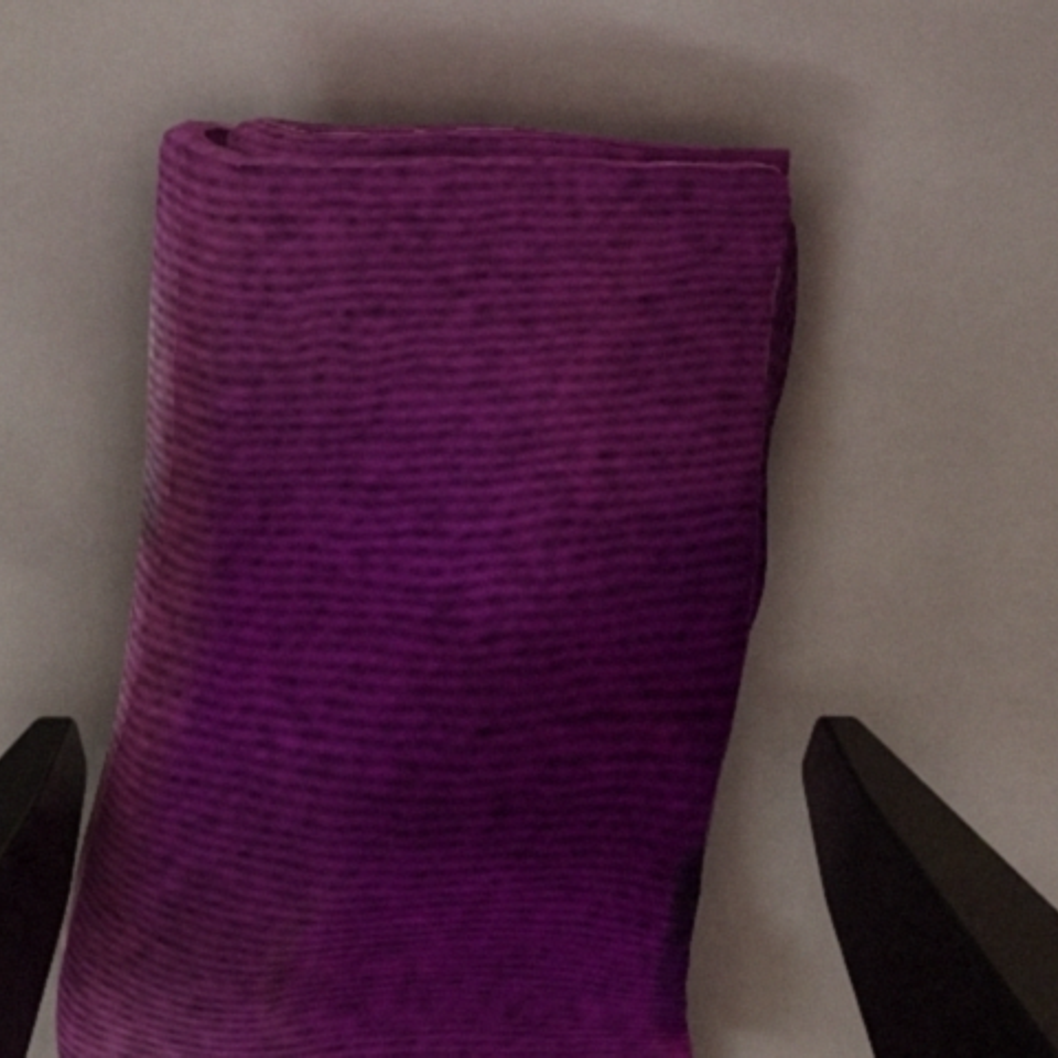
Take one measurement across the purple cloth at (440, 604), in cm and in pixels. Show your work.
Real span ≈ 6.9 cm
Edge pixels: (136, 567), (749, 643)
Span in the image = √((749 - 136)² + (643 - 567)²) = 618 px
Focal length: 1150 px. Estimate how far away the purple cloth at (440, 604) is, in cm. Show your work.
Depth = focal length × real span / span in the image = 1150 × 6.9 / 618 = 12.8 cm
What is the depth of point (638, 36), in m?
0.134
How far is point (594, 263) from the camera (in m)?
0.117
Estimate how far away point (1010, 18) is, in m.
0.134
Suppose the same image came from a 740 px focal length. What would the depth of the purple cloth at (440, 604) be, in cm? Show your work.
Depth = focal length × real span / span in the image = 740 × 6.9 / 618 = 8.3 cm
